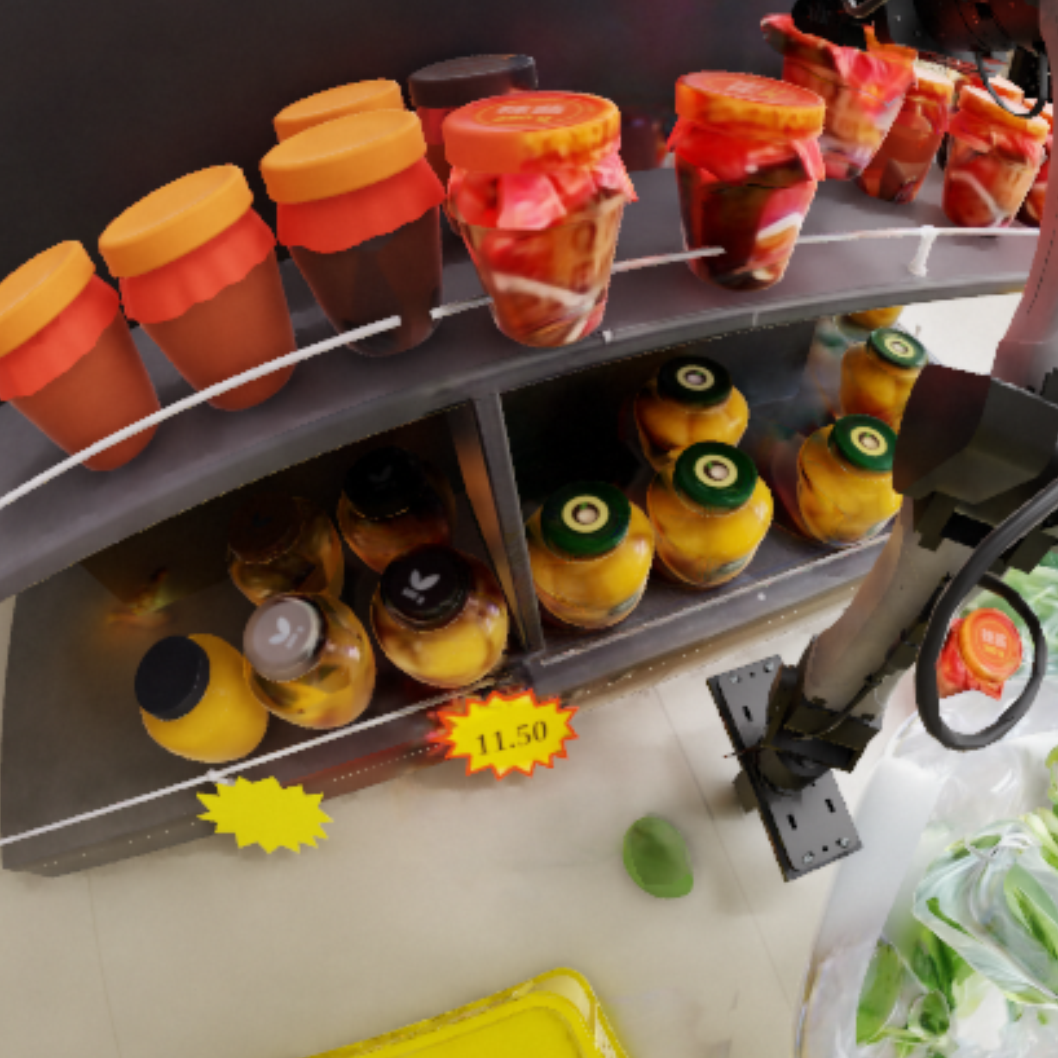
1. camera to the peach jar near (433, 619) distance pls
about 52.2 centimeters
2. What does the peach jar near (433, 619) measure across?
about 12.9 centimeters
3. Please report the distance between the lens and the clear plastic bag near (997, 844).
about 42.5 centimeters
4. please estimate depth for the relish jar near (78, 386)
about 26.4 centimeters
